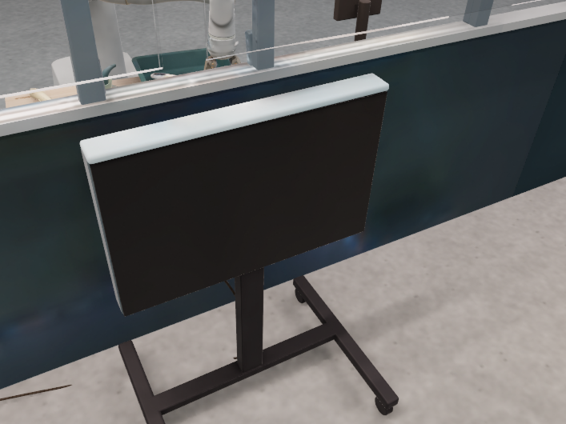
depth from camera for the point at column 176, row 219 Approx. 102.6 centimetres
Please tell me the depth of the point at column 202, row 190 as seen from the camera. Approx. 101.7 centimetres
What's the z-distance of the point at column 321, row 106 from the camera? Approx. 103.8 centimetres
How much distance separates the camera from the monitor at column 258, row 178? Approx. 106.8 centimetres
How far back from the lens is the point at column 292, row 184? Approx. 112.2 centimetres
